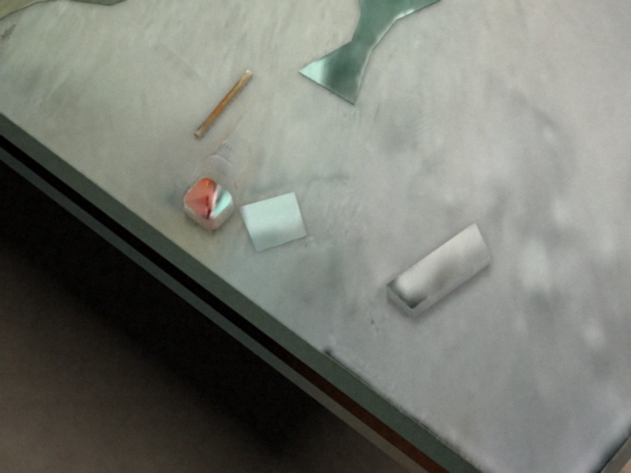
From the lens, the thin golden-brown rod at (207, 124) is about 381 cm away.
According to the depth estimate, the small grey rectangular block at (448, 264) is 366 cm from the camera.
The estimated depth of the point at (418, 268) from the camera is 366 cm.
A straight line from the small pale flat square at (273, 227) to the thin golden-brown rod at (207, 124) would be 21 cm long.
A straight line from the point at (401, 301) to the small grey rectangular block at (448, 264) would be 9 cm long.
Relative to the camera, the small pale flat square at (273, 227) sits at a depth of 373 cm.
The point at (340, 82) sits 384 cm from the camera.
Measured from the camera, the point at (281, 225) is 373 cm away.
